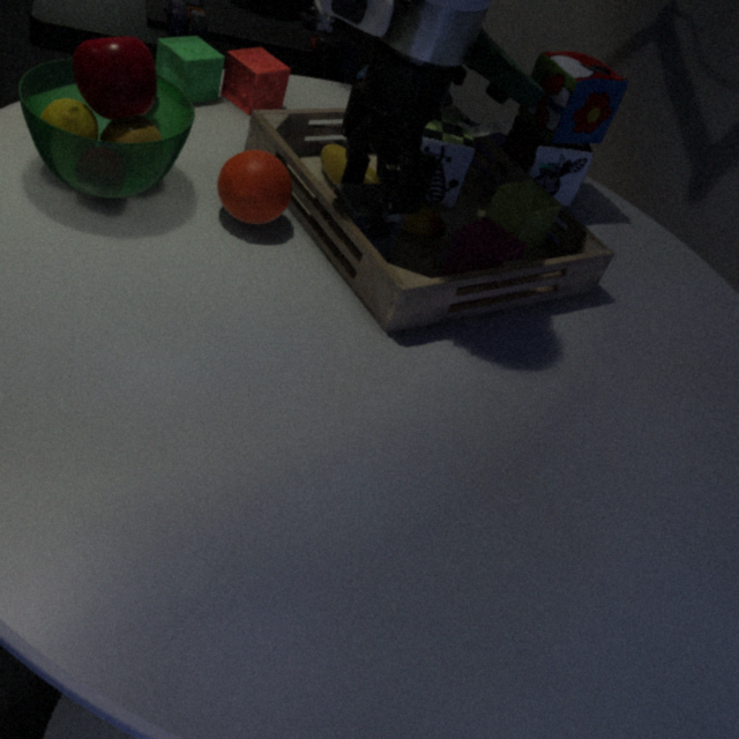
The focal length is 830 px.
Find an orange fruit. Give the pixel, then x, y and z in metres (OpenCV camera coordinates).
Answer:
(265, 181), at (-0.097, -0.174, 0.772)

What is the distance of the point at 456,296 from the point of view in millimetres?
772

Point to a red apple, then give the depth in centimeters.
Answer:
[113,92], 74.9 centimeters

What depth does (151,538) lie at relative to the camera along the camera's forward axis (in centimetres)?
53.8

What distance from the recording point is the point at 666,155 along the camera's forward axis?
157.6 cm

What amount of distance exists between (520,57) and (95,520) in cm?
192.0

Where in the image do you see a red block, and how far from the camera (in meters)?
[247,74], 0.954 meters

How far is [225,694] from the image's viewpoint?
478 millimetres

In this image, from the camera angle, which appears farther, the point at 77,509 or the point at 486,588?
the point at 486,588

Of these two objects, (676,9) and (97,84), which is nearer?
(97,84)

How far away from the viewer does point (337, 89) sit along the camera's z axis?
1092 millimetres

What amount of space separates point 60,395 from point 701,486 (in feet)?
1.743

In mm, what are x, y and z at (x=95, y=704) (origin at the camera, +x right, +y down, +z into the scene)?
(-149, 183, 455)

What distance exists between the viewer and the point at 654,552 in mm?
652

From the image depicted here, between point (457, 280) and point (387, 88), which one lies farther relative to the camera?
point (457, 280)

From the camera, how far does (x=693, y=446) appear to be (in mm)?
761

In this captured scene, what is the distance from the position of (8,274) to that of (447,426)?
378 millimetres

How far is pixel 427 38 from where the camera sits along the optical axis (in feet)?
2.161

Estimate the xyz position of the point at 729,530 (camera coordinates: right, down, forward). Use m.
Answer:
(0.299, 0.134, 0.693)

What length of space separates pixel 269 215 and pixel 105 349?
225 mm
